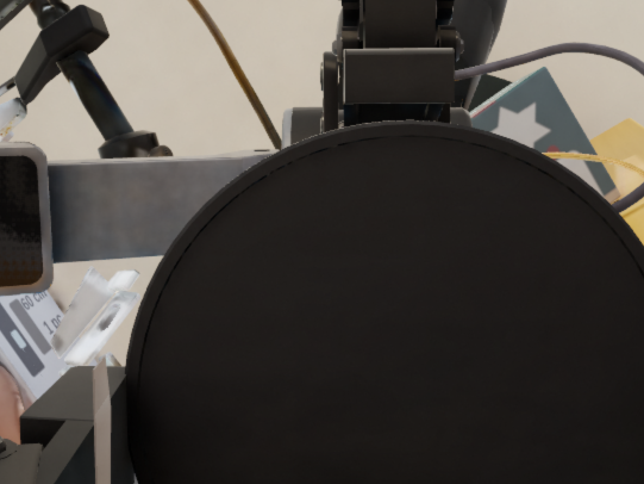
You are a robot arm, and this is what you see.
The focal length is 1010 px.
Determine whether the angular white bracket @ (97, 297) is located at a distance greater than 40 cm from the camera.
[1] No [2] Yes
2

Estimate how far from the lens the black stand @ (61, 47) is.
[1] 117.6 cm [2] 172.5 cm [3] 54.7 cm [4] 80.2 cm
3

Which has the larger depth value, pixel (336, 371) or pixel (47, 308)?
[1] pixel (47, 308) [2] pixel (336, 371)
1

Find the depth of pixel (433, 299).
[1] 21.2 cm [2] 11.8 cm
2

Camera-to-pixel (270, 305) range?
[1] 4.9 cm [2] 11.8 cm [3] 7.6 cm
2

